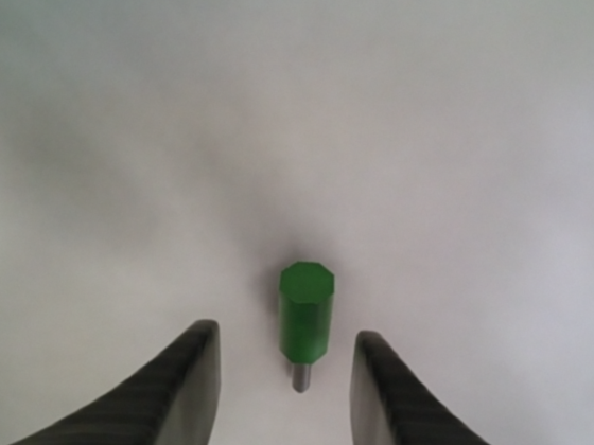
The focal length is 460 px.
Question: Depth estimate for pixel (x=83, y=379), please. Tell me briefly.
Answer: It's 16.0 cm away.

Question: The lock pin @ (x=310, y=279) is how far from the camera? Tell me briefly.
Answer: Approximately 11.6 cm.

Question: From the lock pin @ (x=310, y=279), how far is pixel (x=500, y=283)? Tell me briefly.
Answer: About 5.5 cm.

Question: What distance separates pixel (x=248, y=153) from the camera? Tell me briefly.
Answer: Close to 11.0 cm.

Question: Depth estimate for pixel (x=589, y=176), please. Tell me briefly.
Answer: Approximately 10.9 cm.

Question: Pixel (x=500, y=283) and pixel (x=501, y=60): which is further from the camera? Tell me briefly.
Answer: Pixel (x=500, y=283) lies farther out.

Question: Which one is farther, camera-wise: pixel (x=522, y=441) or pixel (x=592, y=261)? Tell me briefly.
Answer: I'd go with pixel (x=522, y=441).

